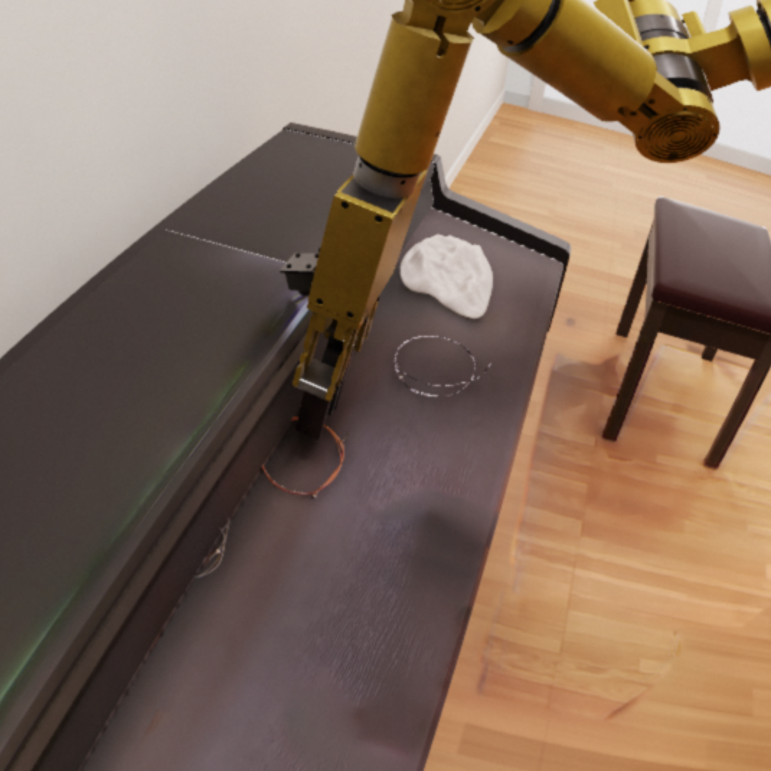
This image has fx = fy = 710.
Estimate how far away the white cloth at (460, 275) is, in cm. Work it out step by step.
Actual size ≈ 11.0 cm
Edge pixels: (409, 250), (491, 291)
Size in pixels = √((491 - 409)² + (291 - 250)²) = 92 px
Depth = focal length × actual size / size in pixels = 710 × 11.0 / 92 = 84.9 cm
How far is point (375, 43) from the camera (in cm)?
143.0
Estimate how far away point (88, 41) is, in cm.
57.7
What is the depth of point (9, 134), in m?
0.51
